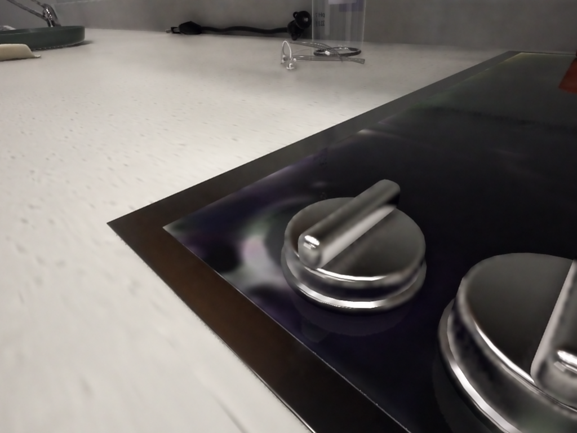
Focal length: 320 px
The real-world distance between the black cable at <298, 25> and the surface at <318, 412> is approximately 27 inches.
From the camera's viewpoint, the closer of the clear safety glasses at <287, 61> and the black cable at <298, 25> is the clear safety glasses.
The photo places the surface at <539, 254> at a depth of 3 inches.
In this photo, of the surface at <318, 412> and the surface at <498, 115>, the more distant one is the surface at <498, 115>.
The z-distance from the camera to the surface at <31, 429> is 3 inches.
From the viewpoint of this photo, the hob knob at <352, 278> is 3 inches away.
The camera sees the surface at <60, 79> at a depth of 17 inches.
